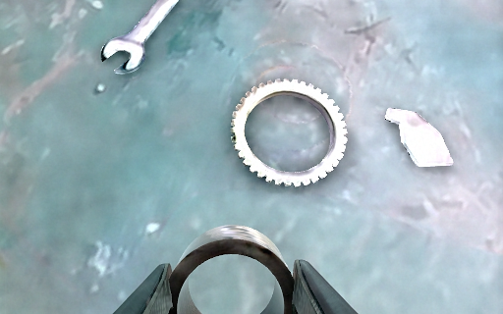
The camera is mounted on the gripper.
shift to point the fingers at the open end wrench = left by 6.1 centimeters, then up by 6.7 centimeters
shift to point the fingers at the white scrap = right by 13.2 centimeters, then up by 0.0 centimeters
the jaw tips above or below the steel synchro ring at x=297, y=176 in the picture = below
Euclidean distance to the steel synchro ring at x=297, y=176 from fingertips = 11.6 centimeters
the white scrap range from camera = 22.7 centimeters
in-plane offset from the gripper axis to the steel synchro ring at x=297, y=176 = right by 4.3 centimeters, then down by 2.3 centimeters
